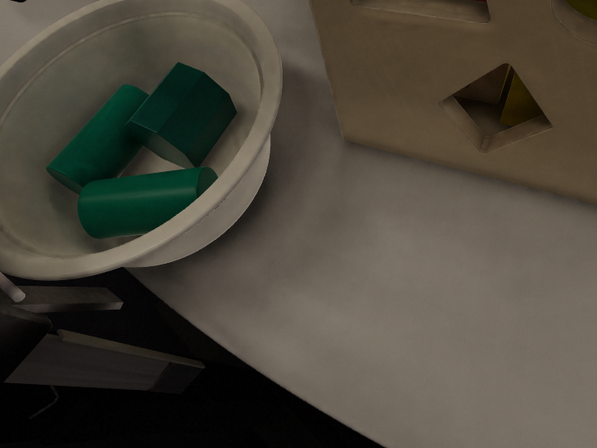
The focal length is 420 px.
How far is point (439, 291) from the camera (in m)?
0.178
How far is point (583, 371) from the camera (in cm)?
15.5
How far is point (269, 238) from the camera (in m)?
0.204
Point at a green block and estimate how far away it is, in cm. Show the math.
Position in the image: (180, 131)
Opposite edges: (152, 91), (215, 143)
Apparent size = sqrt((215 - 152)**2 + (143 - 91)**2) = 82 px
Actual size ~ 4.0 cm
Depth = focal length * actual size / apparent size = 420 * 4.0 / 82 = 20.5 cm
